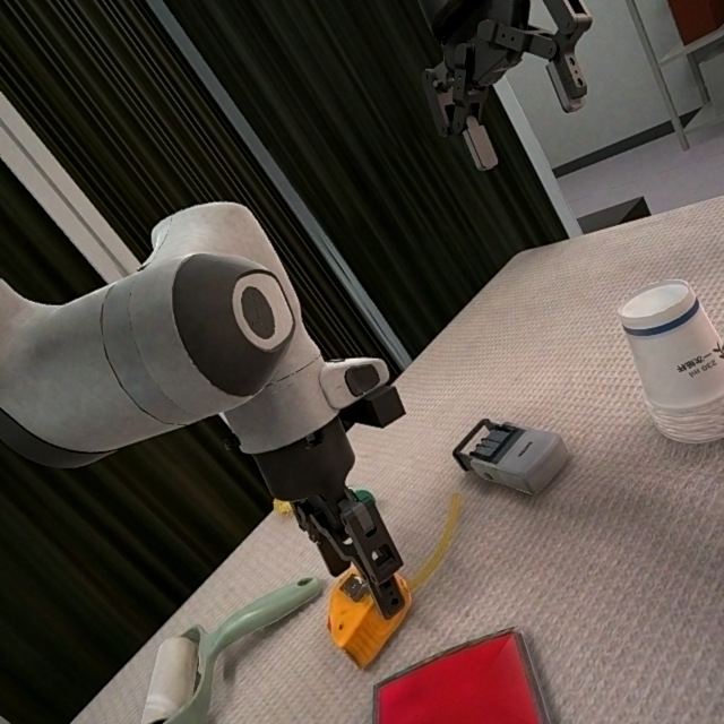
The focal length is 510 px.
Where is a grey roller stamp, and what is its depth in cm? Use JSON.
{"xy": [533, 462], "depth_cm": 46.4}
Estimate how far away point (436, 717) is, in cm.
33.6
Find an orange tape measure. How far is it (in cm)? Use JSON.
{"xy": [350, 627], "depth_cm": 41.2}
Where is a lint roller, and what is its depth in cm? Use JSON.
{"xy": [169, 677], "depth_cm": 49.4}
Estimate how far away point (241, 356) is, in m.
0.277
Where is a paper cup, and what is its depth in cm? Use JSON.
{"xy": [662, 358], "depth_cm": 39.3}
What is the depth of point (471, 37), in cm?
41.8
